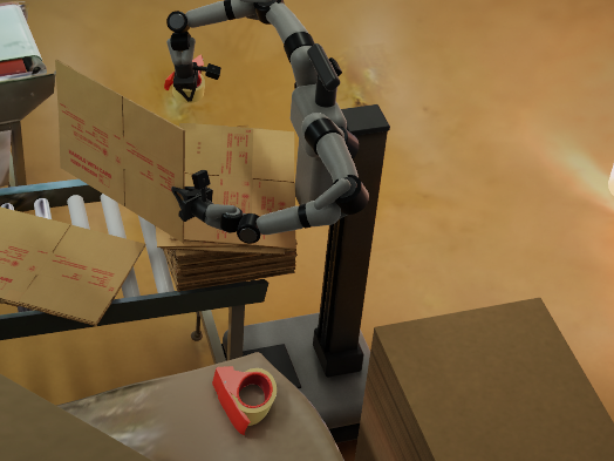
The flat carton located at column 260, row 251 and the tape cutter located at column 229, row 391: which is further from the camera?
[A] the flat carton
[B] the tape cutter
A
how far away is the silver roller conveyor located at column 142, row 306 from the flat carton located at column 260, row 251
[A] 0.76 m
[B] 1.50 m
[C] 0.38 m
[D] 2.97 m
C
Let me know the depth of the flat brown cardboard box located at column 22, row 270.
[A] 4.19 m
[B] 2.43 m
A
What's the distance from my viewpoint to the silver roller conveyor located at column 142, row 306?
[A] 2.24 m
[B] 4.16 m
B
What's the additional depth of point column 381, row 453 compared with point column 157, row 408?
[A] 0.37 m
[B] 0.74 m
B
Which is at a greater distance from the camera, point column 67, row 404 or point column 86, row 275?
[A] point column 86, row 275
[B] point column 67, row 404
A
